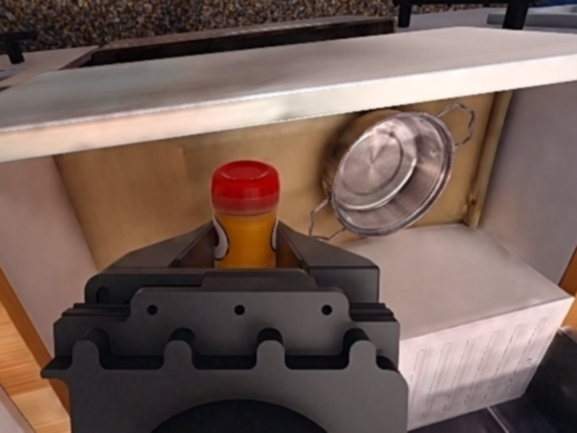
Aiming the tool tip at the silver metal container at (370, 195) without moving forward requires 9.9 cm to the right and 0.8 cm up.
The silver metal container at (370, 195) lies ahead of the gripper tips, along the gripper axis, by 10.7 cm.
